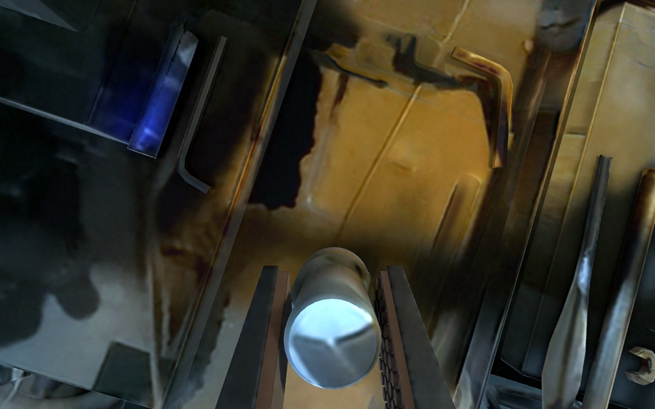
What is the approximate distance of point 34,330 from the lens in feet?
0.658

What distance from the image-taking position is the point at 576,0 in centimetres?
23.6

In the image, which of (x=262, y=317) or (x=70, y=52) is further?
(x=70, y=52)

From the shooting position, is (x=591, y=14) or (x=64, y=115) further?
(x=591, y=14)

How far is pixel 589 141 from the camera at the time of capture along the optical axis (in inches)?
9.89

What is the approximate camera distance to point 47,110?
16.1 centimetres

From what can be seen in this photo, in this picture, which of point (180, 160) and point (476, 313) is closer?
point (180, 160)

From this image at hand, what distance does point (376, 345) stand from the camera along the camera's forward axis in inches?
2.96

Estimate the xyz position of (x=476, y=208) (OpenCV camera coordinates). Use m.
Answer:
(0.102, 0.002, 0.231)

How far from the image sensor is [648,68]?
0.257 meters

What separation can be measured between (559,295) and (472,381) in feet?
0.308

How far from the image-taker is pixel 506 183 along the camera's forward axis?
0.766ft

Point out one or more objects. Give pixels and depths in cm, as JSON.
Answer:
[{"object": "combination wrench", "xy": [649, 365], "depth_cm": 24.0}, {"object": "long metal rod", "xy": [595, 399], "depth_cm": 23.0}, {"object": "blue bar", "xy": [183, 39], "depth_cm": 19.8}, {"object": "hex key", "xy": [204, 94], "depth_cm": 20.7}, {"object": "silver metal cylinder", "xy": [345, 353], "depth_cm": 7.5}]

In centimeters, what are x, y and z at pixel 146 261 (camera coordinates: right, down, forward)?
(-11.0, 3.5, 20.6)

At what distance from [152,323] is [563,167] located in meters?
0.314

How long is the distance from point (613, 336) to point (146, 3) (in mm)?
352

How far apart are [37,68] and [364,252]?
20.0 cm

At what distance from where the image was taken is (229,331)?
21.7 cm
